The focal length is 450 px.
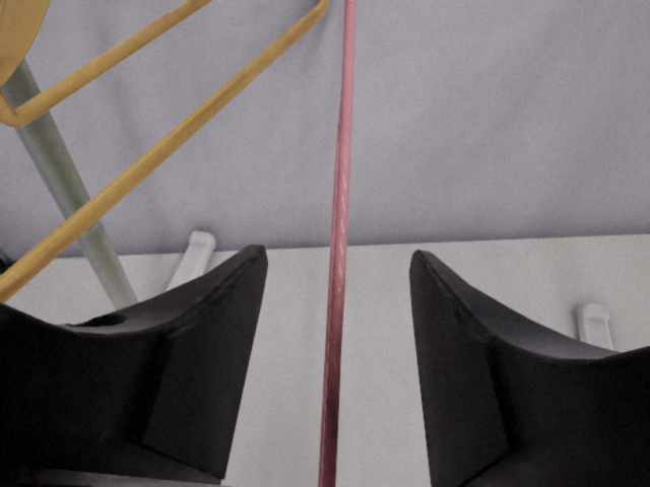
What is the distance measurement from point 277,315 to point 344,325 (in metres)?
0.087

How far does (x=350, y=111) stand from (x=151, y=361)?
0.375ft

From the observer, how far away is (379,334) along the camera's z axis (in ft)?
1.827

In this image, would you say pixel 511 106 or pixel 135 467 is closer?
pixel 135 467

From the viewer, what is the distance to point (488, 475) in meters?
0.078

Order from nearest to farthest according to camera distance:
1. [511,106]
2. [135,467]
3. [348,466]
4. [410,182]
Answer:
[135,467], [348,466], [511,106], [410,182]

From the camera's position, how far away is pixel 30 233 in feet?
2.040

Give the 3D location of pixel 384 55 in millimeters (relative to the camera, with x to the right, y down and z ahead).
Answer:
(60, -189, 447)

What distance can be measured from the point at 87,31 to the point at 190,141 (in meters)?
0.144

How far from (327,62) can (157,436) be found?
1.431ft

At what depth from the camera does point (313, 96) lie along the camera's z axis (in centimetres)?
47.9

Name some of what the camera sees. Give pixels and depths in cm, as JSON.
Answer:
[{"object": "yellow hanger", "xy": [34, 267], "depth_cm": 21.8}, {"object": "pink hanger", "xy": [345, 152], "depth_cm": 15.3}]

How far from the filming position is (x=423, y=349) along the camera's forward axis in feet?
0.421

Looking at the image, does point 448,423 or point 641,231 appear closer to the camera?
point 448,423

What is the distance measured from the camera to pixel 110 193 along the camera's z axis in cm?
24.4

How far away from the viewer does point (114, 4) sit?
0.395m

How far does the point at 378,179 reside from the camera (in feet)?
1.903

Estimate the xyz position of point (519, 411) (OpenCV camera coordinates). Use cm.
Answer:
(2.9, 2.5, 6.6)
